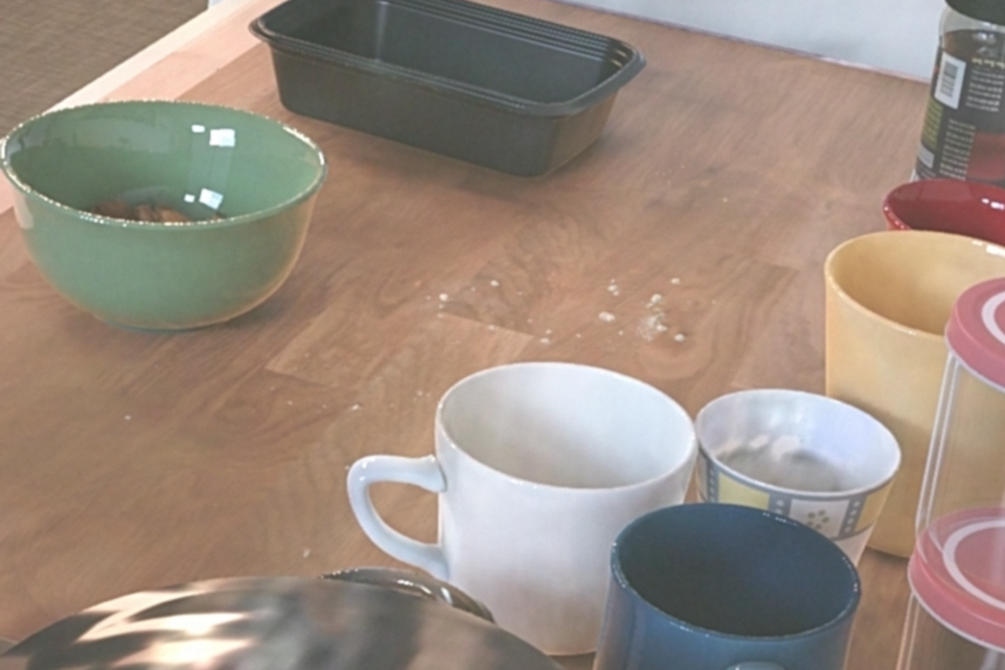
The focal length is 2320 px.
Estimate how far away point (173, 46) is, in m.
1.578
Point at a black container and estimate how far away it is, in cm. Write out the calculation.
Pixel: (481, 62)
Opposite edges: (248, 25), (608, 118)
Size in pixels = sqrt((608 - 248)**2 + (118 - 25)**2) = 372 px
Physical size ~ 22.0 cm
Depth = focal length * physical size / size in pixels = 2320 * 22.0 / 372 = 137.2 cm
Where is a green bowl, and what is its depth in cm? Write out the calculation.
Pixel: (69, 149)
Opposite edges: (16, 216), (310, 216)
Size in pixels = 310 - 16 = 294 px
Physical size ~ 13.7 cm
Depth = focal length * physical size / size in pixels = 2320 * 13.7 / 294 = 108.1 cm
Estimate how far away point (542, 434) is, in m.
0.971
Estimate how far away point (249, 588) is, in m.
0.780
